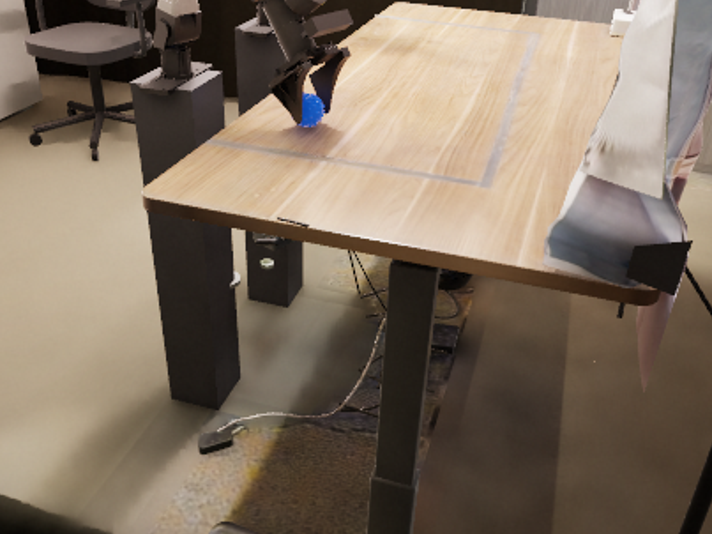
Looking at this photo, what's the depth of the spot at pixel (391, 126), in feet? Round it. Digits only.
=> 4
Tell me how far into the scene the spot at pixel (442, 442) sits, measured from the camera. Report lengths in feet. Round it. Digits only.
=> 6
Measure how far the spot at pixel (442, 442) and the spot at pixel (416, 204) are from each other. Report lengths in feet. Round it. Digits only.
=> 3
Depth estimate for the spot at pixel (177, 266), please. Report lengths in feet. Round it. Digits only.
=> 5
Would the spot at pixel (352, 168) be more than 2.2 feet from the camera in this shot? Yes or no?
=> yes
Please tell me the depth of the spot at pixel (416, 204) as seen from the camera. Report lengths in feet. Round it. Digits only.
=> 3
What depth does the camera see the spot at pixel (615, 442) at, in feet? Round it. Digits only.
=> 6
